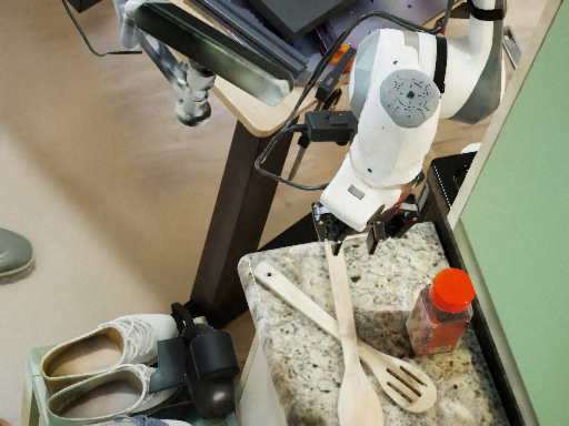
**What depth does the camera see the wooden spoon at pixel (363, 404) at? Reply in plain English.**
2.37 m or so.

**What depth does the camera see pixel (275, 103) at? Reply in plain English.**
2.02 m or so.

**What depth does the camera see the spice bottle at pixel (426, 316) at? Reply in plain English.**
2.36 m or so.

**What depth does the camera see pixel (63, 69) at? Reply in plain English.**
3.61 m or so.

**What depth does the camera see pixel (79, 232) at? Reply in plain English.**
3.43 m or so.

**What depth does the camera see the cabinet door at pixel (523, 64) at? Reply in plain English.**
1.62 m or so.

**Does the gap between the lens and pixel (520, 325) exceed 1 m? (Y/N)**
Y

